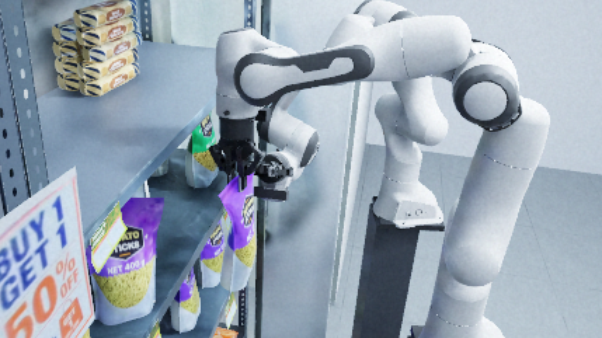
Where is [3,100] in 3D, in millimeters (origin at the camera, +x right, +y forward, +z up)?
(-335, 610, 77)

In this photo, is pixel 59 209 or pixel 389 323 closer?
pixel 59 209

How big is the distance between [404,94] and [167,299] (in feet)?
2.79

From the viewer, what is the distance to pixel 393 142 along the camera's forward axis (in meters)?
1.72

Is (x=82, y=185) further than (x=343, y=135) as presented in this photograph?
No

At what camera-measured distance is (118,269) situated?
113.9 centimetres

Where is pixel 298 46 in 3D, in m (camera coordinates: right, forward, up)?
(-0.009, 1.815, 0.400)

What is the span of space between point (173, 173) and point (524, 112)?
1.14m

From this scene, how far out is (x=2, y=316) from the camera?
0.66 m

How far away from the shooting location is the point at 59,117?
1.22m

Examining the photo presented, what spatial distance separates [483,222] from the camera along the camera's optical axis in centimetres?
106.0

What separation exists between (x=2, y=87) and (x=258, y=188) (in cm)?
88.1

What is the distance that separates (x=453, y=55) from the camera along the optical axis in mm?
966

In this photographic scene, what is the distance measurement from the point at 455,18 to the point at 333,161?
3.448ft

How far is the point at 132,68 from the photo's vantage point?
1.43 meters

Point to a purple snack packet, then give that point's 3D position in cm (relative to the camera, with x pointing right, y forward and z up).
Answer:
(239, 213), at (-13.4, 120.8, -9.7)

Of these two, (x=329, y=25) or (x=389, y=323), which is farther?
(x=389, y=323)

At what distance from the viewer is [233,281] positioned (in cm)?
127.7
